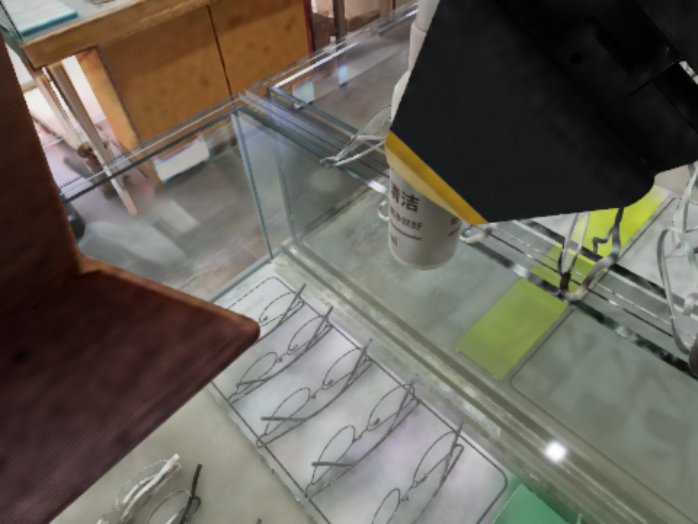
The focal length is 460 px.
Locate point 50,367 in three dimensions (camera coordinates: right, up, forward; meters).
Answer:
(-0.162, -0.057, 0.239)

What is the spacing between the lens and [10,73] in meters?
0.13

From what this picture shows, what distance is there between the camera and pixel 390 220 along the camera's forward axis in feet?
0.61

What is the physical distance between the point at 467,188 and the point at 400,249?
0.230ft

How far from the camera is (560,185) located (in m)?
0.11

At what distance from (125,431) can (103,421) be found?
0.045 feet

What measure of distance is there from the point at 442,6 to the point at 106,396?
0.750ft

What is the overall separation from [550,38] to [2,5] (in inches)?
58.56

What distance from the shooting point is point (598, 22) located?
3.68 inches

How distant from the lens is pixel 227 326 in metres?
0.25

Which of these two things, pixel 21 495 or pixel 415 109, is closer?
pixel 415 109

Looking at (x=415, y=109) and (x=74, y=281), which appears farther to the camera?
(x=74, y=281)

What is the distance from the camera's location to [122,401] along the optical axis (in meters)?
0.23

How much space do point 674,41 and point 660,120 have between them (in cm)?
2.5

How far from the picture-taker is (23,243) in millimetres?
209

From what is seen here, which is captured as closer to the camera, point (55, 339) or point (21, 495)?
point (21, 495)

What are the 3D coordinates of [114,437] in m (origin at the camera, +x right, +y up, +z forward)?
(-0.112, -0.084, 0.213)

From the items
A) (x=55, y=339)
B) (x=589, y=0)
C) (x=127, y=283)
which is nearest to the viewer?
(x=589, y=0)

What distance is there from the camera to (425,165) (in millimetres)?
120

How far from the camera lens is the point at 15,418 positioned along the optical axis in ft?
0.72

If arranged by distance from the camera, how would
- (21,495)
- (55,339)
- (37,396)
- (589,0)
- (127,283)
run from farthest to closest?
(127,283) > (55,339) > (37,396) > (21,495) > (589,0)

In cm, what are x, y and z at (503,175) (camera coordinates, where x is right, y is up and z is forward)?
(3.6, 2.0, 11.2)
